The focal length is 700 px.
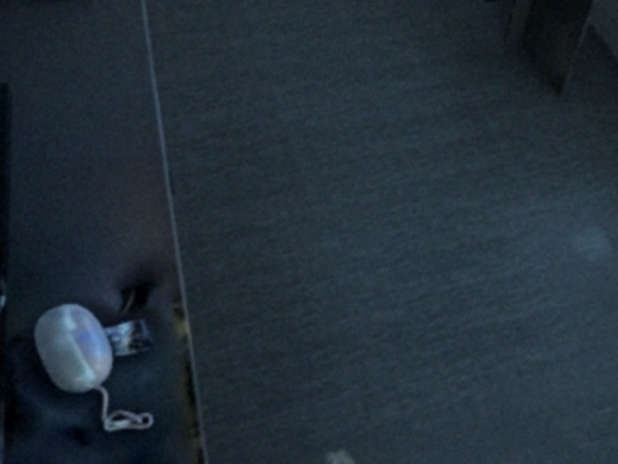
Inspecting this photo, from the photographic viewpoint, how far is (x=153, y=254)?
2.302 feet

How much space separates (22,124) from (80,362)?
32.7cm

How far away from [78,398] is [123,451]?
0.064m

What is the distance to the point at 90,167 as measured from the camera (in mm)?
771

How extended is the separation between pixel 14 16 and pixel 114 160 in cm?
28.6

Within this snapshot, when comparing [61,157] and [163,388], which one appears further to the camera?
[61,157]

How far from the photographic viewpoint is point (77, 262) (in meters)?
0.699

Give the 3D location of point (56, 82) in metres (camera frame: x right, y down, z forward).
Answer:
(-0.287, -0.170, 0.850)

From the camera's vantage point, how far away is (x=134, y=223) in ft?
2.378

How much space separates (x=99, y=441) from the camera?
59.2 centimetres

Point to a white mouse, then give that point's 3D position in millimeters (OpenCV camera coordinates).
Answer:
[65,335], at (-205, 88, 617)

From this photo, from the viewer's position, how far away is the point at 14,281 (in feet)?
2.260

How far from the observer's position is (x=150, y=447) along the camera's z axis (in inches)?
23.08

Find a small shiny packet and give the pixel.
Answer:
[133,333]

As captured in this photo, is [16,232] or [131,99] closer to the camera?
[16,232]

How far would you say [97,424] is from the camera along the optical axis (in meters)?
0.601

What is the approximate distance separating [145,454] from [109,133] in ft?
1.214

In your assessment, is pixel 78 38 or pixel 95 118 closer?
pixel 95 118

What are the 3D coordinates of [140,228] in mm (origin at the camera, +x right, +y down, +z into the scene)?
(-167, -3, 721)
